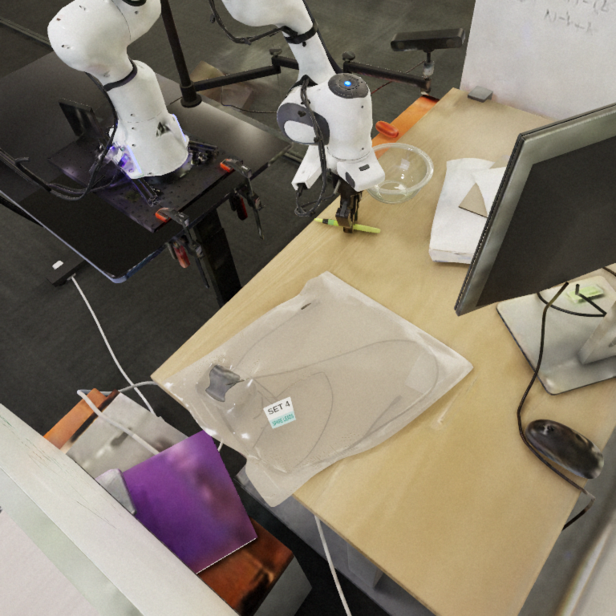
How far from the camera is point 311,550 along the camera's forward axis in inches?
56.65

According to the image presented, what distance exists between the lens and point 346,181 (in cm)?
99.1

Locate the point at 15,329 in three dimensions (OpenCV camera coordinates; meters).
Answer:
(-1.138, 0.083, 1.975)

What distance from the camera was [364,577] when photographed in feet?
4.148

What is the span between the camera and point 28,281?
6.939 feet

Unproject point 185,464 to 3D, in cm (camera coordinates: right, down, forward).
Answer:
(-24.3, 31.2, 100.8)

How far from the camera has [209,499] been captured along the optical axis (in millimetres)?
973

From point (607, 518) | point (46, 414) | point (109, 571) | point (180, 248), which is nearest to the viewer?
point (109, 571)

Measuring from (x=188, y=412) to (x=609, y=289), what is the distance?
128.8 centimetres

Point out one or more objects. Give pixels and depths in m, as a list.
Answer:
- white cable (86, 398): 1.112 m
- translucent plastic bag (330, 338): 0.982 m
- white packaging (451, 238): 1.077 m
- black computer mouse (561, 449): 0.812 m

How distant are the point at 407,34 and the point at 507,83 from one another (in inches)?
14.09

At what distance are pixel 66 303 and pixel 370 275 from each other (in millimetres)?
1449

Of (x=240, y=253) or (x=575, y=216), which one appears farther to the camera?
(x=240, y=253)

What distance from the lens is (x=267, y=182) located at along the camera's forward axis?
235.5 centimetres

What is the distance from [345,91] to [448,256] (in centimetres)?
39.7

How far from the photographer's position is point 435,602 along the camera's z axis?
73.4cm

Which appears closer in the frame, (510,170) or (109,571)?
(109,571)

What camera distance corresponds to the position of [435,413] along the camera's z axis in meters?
0.899
